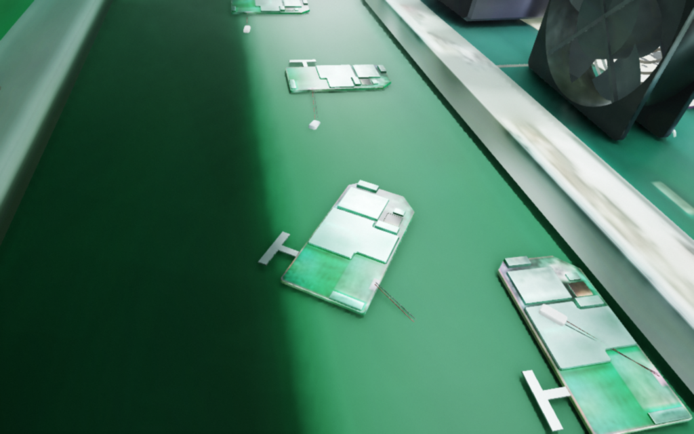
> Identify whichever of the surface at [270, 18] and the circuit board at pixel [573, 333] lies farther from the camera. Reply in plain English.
The surface at [270, 18], I'd say.
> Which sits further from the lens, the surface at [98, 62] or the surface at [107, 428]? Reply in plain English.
Looks like the surface at [98, 62].
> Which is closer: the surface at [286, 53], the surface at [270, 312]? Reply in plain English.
The surface at [270, 312].
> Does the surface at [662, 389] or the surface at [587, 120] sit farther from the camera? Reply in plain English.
The surface at [587, 120] is further away.
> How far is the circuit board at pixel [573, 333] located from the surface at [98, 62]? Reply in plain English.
About 41.0 cm apart.
